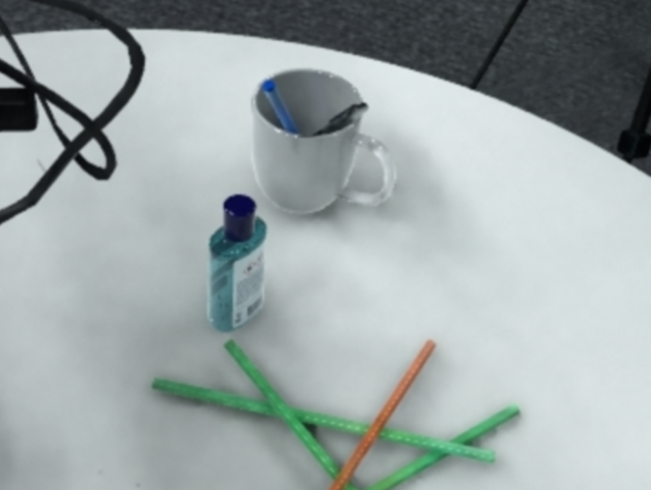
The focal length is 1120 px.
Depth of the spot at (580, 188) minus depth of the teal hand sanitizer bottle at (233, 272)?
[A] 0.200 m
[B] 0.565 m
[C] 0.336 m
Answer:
A
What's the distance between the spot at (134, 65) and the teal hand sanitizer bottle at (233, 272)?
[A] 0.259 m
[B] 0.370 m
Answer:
B
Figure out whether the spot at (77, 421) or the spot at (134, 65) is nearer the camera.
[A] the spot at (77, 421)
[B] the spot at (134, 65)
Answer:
B
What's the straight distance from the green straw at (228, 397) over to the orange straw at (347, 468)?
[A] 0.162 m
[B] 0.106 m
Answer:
B
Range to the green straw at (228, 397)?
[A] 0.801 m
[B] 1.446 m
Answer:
A
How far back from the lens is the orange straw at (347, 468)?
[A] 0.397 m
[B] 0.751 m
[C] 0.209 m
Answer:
B
